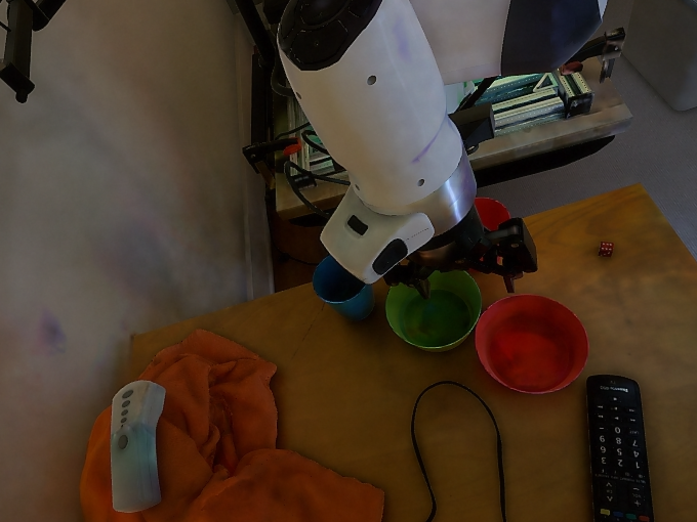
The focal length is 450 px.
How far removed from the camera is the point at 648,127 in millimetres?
1562

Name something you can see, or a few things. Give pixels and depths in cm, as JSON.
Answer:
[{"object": "white remote", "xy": [135, 423], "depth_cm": 46.6}, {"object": "black cord", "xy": [503, 513], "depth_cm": 47.1}, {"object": "grey container", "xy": [663, 30], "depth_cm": 148.5}, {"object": "red bowl", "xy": [527, 345], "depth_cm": 55.4}, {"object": "black remote", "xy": [606, 414], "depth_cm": 47.6}]

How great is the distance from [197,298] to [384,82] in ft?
3.208

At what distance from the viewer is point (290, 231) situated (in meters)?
1.767

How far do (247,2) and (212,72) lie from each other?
92.8cm

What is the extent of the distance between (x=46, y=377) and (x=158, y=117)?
806mm

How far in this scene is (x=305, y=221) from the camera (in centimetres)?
86.9

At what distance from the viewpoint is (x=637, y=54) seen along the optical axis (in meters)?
1.662

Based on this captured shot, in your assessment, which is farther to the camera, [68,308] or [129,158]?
[129,158]

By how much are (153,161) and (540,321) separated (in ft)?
3.150

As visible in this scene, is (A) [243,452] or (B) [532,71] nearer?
(B) [532,71]

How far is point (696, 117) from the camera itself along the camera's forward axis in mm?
1532

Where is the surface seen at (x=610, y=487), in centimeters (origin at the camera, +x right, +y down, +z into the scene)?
(25.6, 22.3, 44.2)

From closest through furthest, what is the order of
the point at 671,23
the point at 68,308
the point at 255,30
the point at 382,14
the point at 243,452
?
the point at 382,14 < the point at 243,452 < the point at 68,308 < the point at 255,30 < the point at 671,23

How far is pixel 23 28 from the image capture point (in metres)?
0.586

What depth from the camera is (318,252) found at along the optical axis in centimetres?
167.9

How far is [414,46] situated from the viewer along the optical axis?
0.251 m

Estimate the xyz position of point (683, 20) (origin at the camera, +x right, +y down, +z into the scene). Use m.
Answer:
(0.993, -0.712, 1.389)
